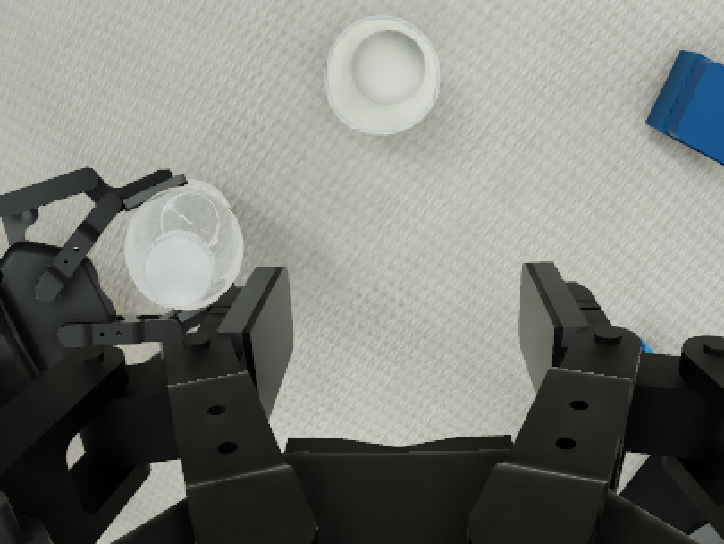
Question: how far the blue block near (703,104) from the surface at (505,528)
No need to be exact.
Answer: Approximately 0.42 meters.

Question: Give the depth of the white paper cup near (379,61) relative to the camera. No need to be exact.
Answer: 0.46 meters, roughly.

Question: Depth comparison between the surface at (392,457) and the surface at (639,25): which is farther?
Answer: The surface at (639,25) is the farther one.

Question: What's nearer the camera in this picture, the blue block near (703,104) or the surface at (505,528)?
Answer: The surface at (505,528) is closer.

